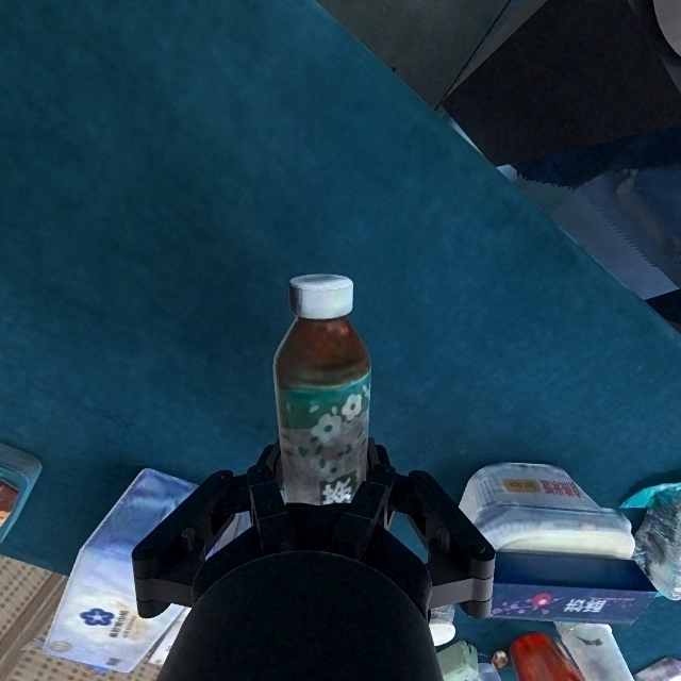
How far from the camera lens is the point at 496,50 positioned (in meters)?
0.33

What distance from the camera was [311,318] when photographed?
0.14 metres

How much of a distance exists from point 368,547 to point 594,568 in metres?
0.34

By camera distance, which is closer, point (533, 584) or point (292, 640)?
point (292, 640)

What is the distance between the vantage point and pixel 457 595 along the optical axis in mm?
113

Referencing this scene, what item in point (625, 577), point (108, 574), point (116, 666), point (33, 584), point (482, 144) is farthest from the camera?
point (33, 584)

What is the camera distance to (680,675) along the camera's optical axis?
0.55 metres

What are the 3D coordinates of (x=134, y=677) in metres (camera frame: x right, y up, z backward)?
(-0.527, -0.861, -0.797)

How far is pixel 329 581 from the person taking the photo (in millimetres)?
77

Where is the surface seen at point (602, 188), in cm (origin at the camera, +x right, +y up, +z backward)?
(33.5, 19.3, -39.8)

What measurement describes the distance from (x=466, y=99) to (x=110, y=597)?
2.387 feet

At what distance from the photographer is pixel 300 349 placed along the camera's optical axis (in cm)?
14.7

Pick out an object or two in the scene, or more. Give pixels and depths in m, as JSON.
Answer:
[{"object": "drink bottle", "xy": [321, 365], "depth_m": 0.144}, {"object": "white plastic food tub", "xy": [521, 477], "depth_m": 0.351}, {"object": "dark blue box", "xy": [522, 582], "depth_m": 0.294}]

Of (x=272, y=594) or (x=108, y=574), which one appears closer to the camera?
(x=272, y=594)

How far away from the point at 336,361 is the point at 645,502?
0.50 metres

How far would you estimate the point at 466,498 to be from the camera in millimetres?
373

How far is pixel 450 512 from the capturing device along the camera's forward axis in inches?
5.38

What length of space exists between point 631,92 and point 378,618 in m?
0.40
